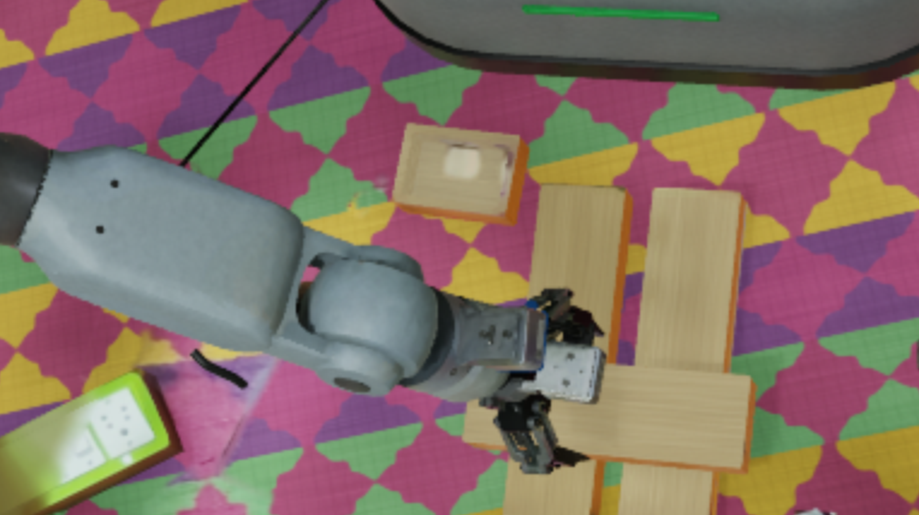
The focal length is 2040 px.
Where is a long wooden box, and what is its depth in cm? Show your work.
Position in the image: (713, 220)
Opposite edges: (645, 274), (738, 283)
Apparent size = sqrt((738 - 645)**2 + (283 - 274)**2) = 93 px
Real size ~ 8.0 cm
Distance from the camera = focal length * real size / apparent size = 2040 * 8.0 / 93 = 175.5 cm
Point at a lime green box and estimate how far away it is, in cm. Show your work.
Position in the image: (143, 436)
Opposite edges: (36, 419), (79, 504)
Apparent size = sqrt((79 - 36)**2 + (504 - 419)**2) = 95 px
Real size ~ 8.8 cm
Distance from the camera = focal length * real size / apparent size = 2040 * 8.8 / 95 = 189.0 cm
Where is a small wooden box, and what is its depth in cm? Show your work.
Position in the image: (499, 160)
Opposite edges: (397, 166), (524, 181)
Apparent size = sqrt((524 - 397)**2 + (181 - 166)**2) = 128 px
Real size ~ 11.6 cm
Distance from the camera = focal length * real size / apparent size = 2040 * 11.6 / 128 = 184.9 cm
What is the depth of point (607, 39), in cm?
169.3
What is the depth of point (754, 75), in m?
1.717
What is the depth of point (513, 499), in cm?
175.2
